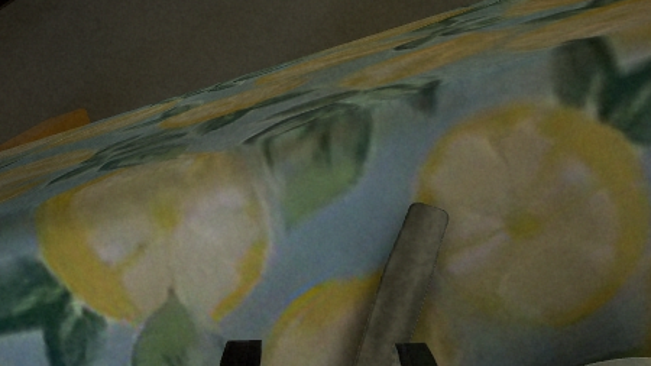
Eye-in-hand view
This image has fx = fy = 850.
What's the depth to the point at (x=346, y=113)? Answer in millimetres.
281 mm
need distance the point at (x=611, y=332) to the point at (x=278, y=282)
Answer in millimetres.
115 mm
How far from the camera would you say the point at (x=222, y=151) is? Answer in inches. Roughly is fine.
11 in
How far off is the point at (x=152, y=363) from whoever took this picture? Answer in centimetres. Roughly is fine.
29 cm
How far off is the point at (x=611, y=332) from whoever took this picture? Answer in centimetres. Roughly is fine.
29 cm
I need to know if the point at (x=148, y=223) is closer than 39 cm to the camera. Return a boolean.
true
